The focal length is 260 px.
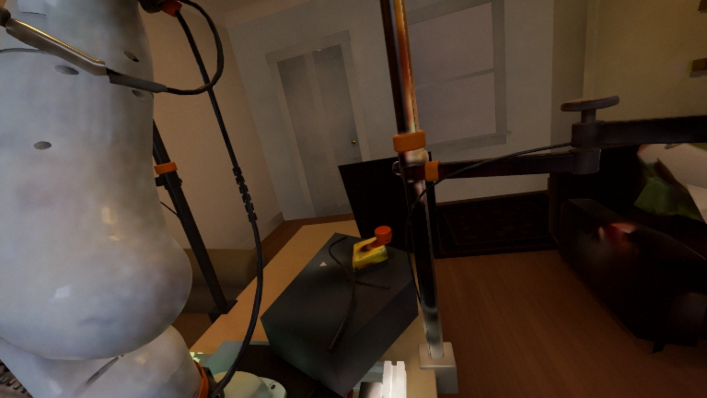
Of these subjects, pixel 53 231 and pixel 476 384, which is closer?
pixel 53 231

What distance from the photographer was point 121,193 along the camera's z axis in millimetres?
226

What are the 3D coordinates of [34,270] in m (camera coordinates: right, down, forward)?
(-0.213, 0.048, 0.172)

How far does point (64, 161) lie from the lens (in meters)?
0.208

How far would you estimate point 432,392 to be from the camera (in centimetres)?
46.5

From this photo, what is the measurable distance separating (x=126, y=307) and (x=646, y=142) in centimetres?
44.9

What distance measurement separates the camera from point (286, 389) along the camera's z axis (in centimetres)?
45.8

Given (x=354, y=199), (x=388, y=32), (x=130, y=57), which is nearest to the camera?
(x=130, y=57)

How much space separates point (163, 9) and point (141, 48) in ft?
0.165

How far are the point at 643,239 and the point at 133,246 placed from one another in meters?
1.618

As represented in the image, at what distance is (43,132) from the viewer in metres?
0.207

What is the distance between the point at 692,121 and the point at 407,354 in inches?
21.31

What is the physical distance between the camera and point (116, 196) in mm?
220

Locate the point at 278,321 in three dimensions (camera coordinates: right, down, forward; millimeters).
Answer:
(-143, 232, 491)

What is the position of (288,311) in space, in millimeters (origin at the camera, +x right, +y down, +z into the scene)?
(-128, 223, 509)

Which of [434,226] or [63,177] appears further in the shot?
[434,226]

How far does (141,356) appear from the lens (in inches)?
10.63

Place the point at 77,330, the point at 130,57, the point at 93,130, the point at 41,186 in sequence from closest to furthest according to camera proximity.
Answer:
the point at 77,330 → the point at 41,186 → the point at 93,130 → the point at 130,57

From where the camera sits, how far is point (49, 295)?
0.163m

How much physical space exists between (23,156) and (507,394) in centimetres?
152.7

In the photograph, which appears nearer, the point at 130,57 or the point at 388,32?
the point at 130,57

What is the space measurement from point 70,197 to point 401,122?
14.04 inches

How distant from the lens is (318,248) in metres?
1.104
